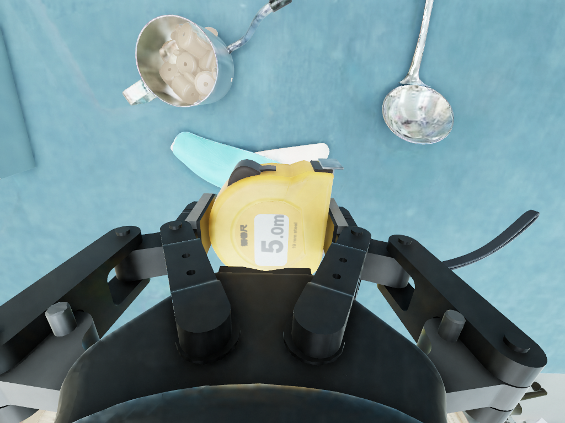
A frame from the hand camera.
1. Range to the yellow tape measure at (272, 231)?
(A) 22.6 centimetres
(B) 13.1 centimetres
(B) 13.1 centimetres
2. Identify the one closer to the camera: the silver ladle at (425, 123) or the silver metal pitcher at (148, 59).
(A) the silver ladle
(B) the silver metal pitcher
(B) the silver metal pitcher
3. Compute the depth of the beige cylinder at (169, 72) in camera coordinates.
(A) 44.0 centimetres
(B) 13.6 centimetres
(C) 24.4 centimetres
(C) 24.4 centimetres
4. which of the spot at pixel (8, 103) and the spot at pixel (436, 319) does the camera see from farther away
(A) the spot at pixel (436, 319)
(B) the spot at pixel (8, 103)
(B) the spot at pixel (8, 103)
